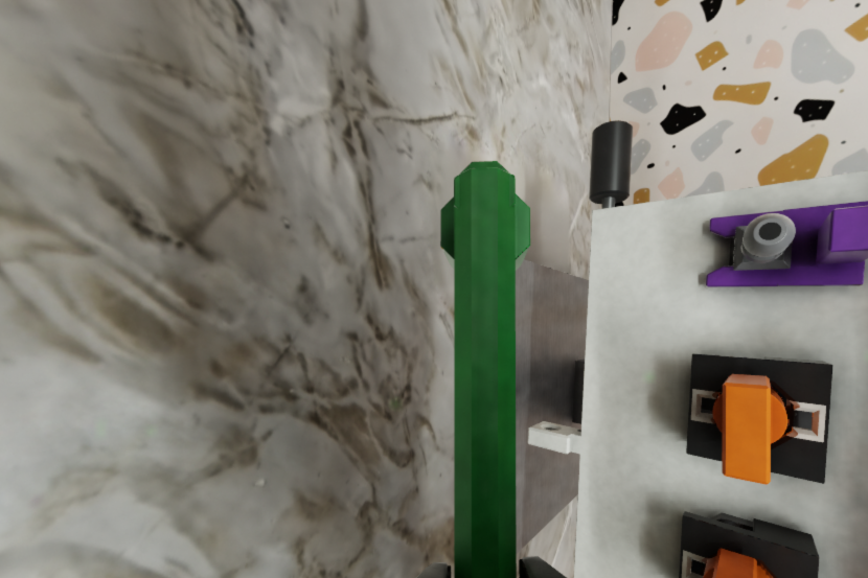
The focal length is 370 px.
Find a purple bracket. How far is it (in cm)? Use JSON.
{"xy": [824, 233], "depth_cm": 12.7}
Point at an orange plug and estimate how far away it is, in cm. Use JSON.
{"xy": [738, 403], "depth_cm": 11.6}
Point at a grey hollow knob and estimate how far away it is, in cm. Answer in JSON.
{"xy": [759, 252], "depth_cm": 12.9}
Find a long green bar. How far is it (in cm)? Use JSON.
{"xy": [489, 231], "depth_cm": 8.1}
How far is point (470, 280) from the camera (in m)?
0.082
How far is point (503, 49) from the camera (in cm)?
26.6
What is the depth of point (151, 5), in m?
0.113
